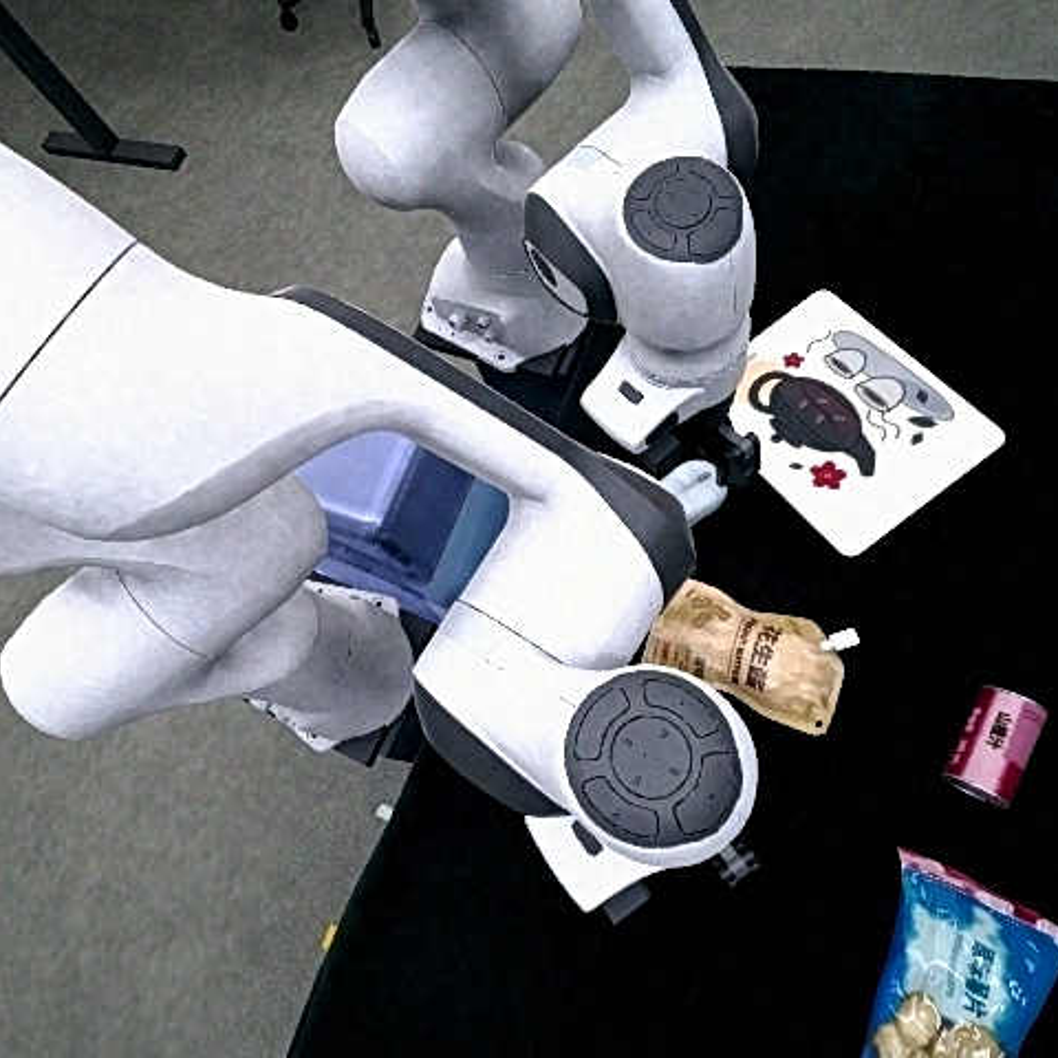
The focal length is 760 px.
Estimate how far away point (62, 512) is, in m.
0.265
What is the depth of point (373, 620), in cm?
79.4
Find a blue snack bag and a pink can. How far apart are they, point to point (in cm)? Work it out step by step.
Blue snack bag: at (970, 959), depth ≈ 60.4 cm
Pink can: at (981, 752), depth ≈ 64.2 cm
Offset in the image plane ≈ 15.8 cm
Depth offset = 64.2 − 60.4 = 3.8 cm
Straight-line distance = √(offset in the image plane² + depth offset²) = √(15.8² + 3.8²) = 16.3 cm
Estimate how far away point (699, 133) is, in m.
0.501
